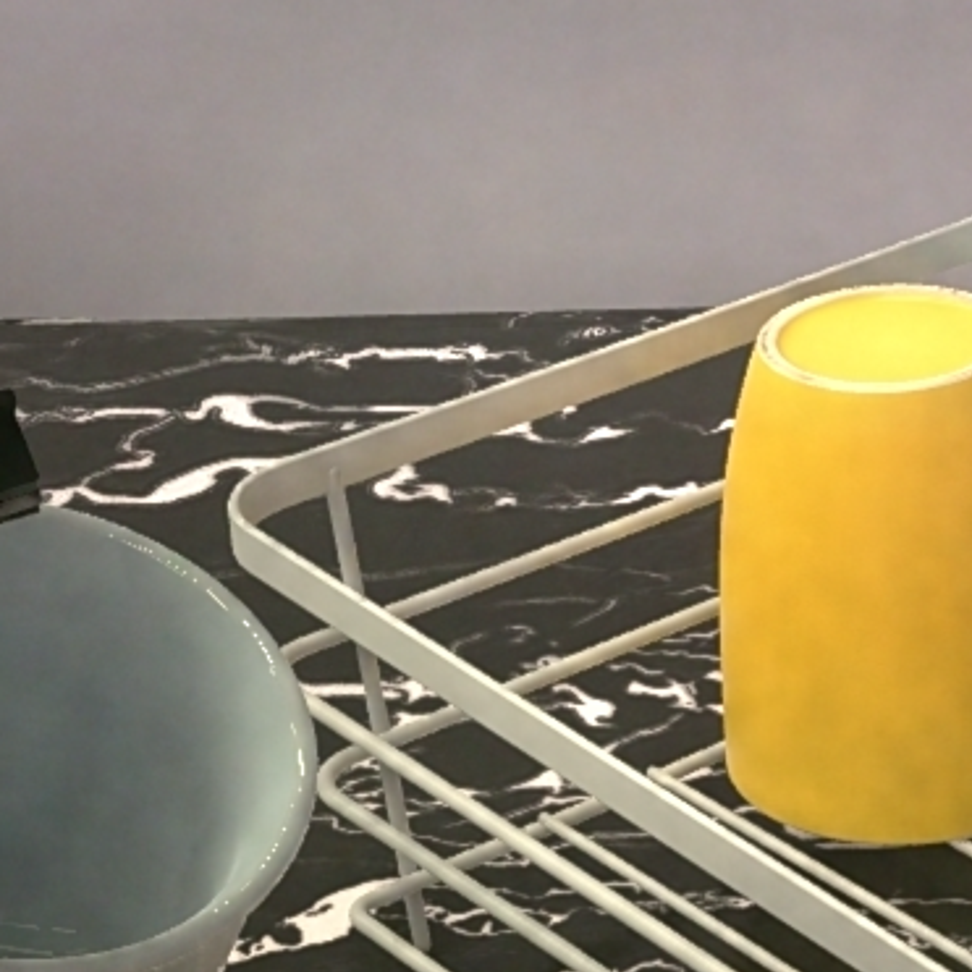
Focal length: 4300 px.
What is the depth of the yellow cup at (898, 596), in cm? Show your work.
Real span ≈ 12.2 cm
Edge pixels: (883, 285), (911, 843)
Span in pixels = √((911 - 883)² + (843 - 285)²) = 559 px
Depth = focal length × real span / span in pixels = 4300 × 12.2 / 559 = 93.8 cm
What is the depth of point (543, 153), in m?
1.287
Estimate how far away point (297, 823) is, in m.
0.594
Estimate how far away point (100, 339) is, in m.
1.225
